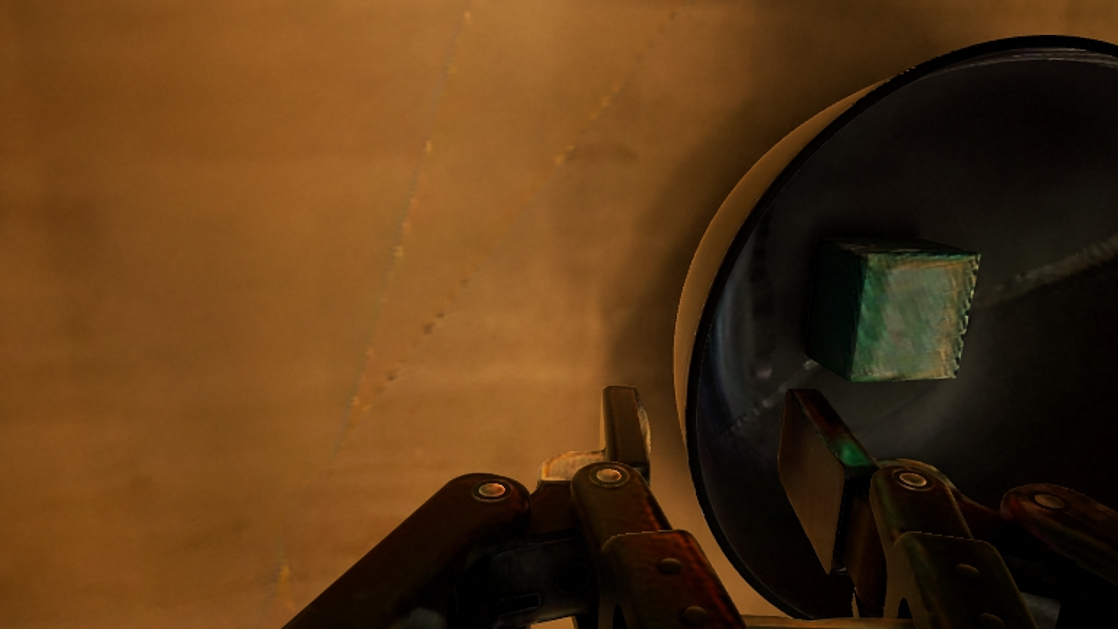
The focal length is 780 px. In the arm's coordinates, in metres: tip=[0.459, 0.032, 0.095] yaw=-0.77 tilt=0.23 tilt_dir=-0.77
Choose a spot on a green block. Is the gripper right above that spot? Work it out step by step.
Green block: pixel (862, 283)
Going straight down, the gripper lands at: (605, 313)
Gap right in the image ~ 0.067 m
Gap up in the image ~ 0.017 m
Image right, in the arm's axes = (cos(yaw), sin(yaw)) = (cos(-0.77), sin(-0.77)) = (0.718, -0.696)
Image up, in the arm's axes = (-sin(yaw), cos(yaw)) = (0.696, 0.718)
Move = gap right * image right + gap up * image up = 0.067 * (0.718, -0.696) + 0.017 * (0.696, 0.718) = (0.060, -0.034) m
Goal = tip + move = (0.459, 0.032) + (0.060, -0.034) = (0.519, -0.002) m
Distance to move = sqrt(0.060**2 + (-0.034)**2) = 0.069 m
Lined up (within 0.02 m)? 0.069 >= 0.02, so no
